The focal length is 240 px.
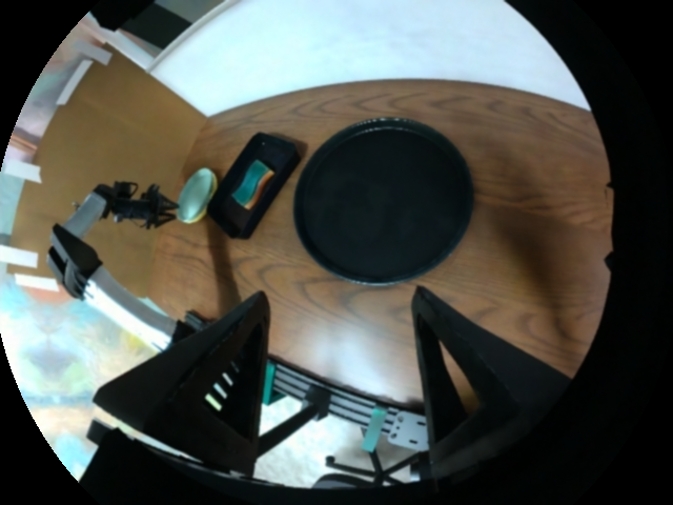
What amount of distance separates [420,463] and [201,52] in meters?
1.039

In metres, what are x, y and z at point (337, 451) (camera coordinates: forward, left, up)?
(1.018, -0.003, -1.126)

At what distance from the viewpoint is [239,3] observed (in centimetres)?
30.4

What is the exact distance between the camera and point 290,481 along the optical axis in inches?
41.32

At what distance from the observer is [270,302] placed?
0.494 meters

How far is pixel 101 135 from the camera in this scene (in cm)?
44.6

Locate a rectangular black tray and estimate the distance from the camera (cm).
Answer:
[277,159], 57.4 cm

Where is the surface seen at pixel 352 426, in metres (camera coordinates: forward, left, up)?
(1.030, -0.087, -0.924)

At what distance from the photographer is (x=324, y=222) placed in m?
0.482

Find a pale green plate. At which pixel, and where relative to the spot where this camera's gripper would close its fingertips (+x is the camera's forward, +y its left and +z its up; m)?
(195, 197), offset (0.567, 0.462, 0.201)

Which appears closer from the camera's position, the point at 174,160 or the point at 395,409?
the point at 395,409

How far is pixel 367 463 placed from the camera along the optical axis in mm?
942

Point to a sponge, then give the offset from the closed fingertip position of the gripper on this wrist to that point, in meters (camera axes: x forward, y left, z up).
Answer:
(256, 174), offset (0.452, 0.204, 0.218)

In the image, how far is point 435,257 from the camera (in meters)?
0.386

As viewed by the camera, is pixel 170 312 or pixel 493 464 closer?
pixel 493 464

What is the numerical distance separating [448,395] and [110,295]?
495 millimetres

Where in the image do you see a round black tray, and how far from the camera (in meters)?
[413,213], 0.417 meters

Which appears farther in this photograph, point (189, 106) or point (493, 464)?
point (189, 106)

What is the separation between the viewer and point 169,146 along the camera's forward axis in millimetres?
717

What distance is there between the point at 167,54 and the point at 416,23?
2.448 ft

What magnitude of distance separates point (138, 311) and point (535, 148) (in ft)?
2.787
